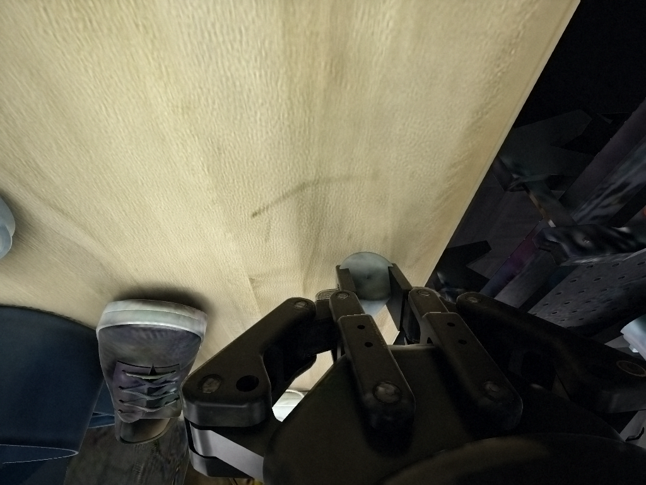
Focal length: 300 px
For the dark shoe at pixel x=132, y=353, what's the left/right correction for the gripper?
Looks like 0.172 m left.
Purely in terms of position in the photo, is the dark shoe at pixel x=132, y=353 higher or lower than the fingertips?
The dark shoe at pixel x=132, y=353 is lower in the photo.
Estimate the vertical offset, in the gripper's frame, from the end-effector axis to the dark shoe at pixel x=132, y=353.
0.081 m down.
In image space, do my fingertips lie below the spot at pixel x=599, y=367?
No.
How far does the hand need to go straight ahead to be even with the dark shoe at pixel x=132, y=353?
I'd say 0.044 m.
